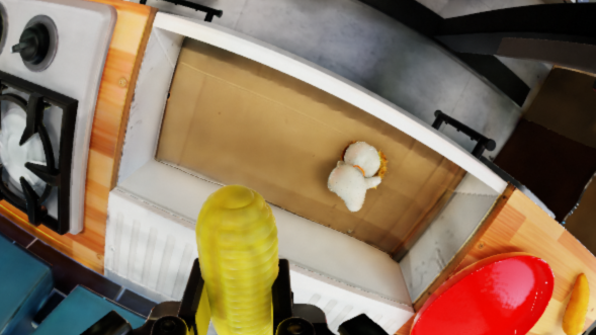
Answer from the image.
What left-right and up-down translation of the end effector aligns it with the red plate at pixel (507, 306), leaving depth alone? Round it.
Right 28 cm; down 13 cm

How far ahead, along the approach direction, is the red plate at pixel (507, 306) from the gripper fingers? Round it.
8 cm

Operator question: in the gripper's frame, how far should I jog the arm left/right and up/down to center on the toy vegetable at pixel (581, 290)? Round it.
Right 40 cm; down 11 cm

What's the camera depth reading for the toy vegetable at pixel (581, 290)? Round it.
22 cm

